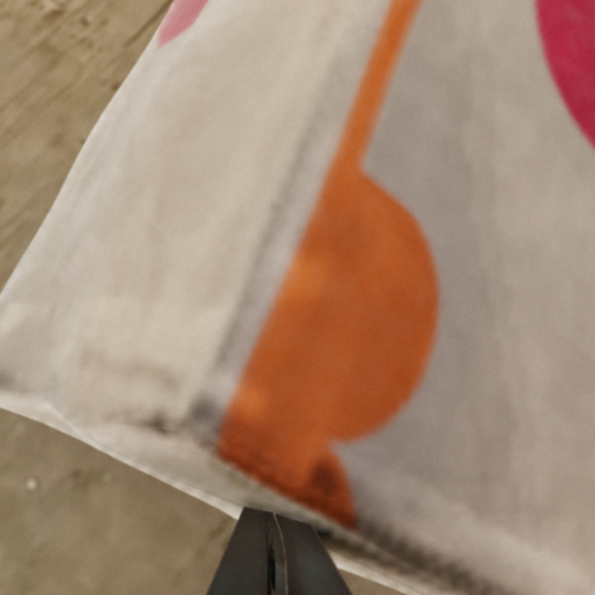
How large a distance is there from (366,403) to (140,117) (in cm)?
5.6

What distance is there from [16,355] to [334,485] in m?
0.059

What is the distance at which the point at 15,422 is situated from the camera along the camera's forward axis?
201mm

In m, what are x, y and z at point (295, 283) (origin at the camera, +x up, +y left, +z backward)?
(0.001, 0.000, -0.076)

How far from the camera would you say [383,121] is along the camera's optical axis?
0.276ft

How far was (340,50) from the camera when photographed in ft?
0.276

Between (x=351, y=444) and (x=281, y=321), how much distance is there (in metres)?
0.015

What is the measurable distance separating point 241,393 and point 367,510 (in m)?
0.019

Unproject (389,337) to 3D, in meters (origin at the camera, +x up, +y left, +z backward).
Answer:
(-0.004, -0.010, -0.083)

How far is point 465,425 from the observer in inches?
3.48

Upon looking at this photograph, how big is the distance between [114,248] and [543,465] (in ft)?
0.192

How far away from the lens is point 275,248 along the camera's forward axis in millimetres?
76

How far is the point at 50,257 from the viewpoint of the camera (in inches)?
4.80

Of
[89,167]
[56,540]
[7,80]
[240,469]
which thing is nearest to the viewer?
[240,469]

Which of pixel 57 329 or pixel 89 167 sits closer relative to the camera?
pixel 57 329

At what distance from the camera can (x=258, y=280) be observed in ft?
0.246

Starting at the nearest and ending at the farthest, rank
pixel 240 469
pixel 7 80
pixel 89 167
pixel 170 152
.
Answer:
pixel 240 469 → pixel 170 152 → pixel 89 167 → pixel 7 80

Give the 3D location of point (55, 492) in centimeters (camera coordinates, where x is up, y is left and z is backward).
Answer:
(-4.9, 6.1, -19.7)

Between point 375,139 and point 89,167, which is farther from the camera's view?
point 89,167

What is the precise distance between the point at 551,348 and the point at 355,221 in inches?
1.33

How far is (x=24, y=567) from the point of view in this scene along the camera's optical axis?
0.191m

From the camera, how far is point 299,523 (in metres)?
0.089
